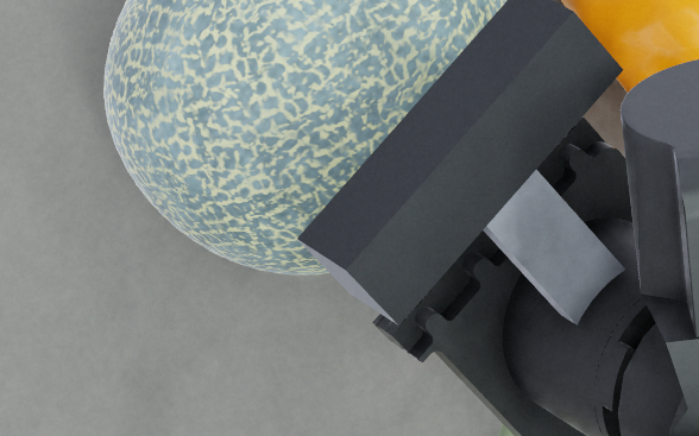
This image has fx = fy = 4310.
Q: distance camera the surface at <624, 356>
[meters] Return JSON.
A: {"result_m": 1.13}
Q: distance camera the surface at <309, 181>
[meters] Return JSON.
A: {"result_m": 1.21}
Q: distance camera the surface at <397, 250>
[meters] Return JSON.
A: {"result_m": 1.11}
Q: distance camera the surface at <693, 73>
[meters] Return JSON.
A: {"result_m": 1.11}
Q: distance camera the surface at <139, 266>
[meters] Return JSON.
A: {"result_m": 1.34}
